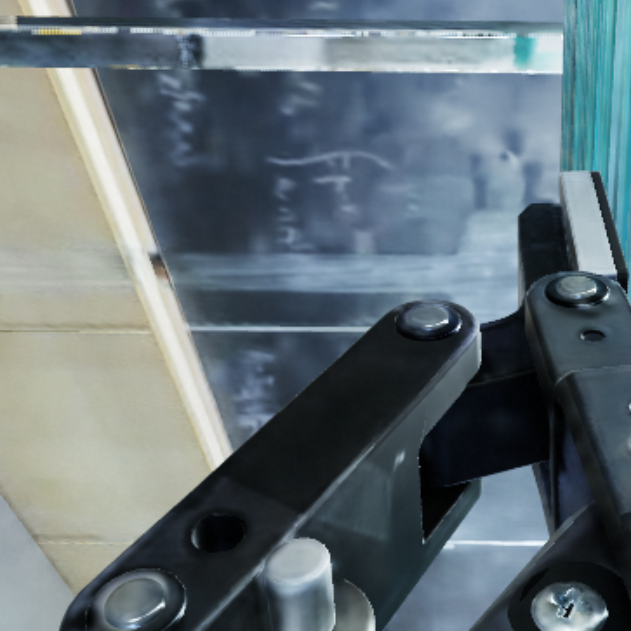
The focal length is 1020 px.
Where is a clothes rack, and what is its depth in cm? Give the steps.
Pixel: (33, 49)
Endpoints: (236, 19), (236, 69)
Span in pixels = 69 - 19 = 50 px
True span ~ 3.0 cm
Distance = focal length * true span / span in pixels = 1020 * 3.0 / 50 = 61.2 cm
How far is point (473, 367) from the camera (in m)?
0.117
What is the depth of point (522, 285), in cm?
13.7
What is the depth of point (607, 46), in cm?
24.7
